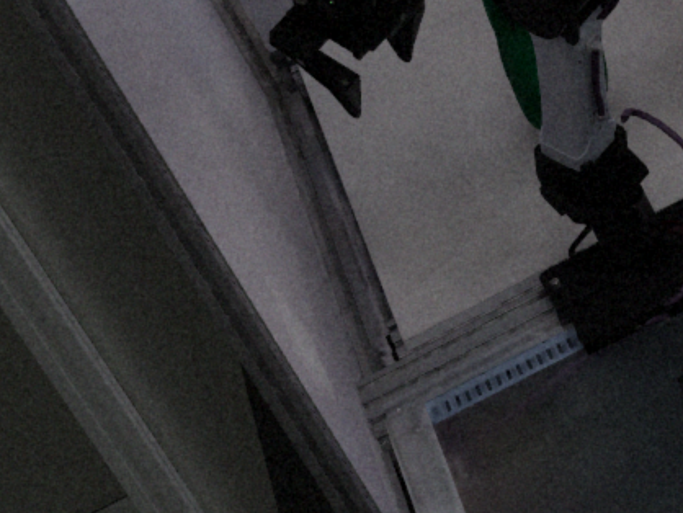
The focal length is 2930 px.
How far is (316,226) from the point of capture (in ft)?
10.81

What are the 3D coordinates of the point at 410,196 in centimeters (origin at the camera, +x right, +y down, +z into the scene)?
(7.5, -6.5, 317.5)

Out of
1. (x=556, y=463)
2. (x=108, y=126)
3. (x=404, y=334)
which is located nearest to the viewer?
(x=108, y=126)

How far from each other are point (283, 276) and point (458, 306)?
0.750ft

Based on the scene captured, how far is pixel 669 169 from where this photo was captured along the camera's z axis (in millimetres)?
2999

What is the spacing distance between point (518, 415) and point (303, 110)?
31.90 inches

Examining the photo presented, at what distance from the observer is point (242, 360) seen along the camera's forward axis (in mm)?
2553

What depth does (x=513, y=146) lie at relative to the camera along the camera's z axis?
316.0cm

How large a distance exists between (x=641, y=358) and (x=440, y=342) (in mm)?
251

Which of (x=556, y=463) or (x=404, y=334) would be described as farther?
(x=404, y=334)

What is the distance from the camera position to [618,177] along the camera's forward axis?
285.4 cm

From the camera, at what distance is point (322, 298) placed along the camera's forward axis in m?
3.08

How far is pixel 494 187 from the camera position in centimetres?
311.7

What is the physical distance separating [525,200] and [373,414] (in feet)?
1.04

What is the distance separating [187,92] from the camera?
9.279 feet

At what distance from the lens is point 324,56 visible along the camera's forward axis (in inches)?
114.44

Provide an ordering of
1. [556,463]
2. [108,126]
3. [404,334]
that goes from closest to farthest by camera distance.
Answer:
[108,126] < [556,463] < [404,334]

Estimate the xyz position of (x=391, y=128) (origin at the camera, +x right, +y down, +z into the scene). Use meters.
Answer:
(0.056, -0.145, 3.300)

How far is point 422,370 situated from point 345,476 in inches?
12.11

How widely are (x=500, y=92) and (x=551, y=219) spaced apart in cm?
27.6

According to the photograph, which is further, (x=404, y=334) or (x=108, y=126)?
(x=404, y=334)

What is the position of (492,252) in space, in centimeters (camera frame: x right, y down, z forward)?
(15.6, -0.4, 302.6)
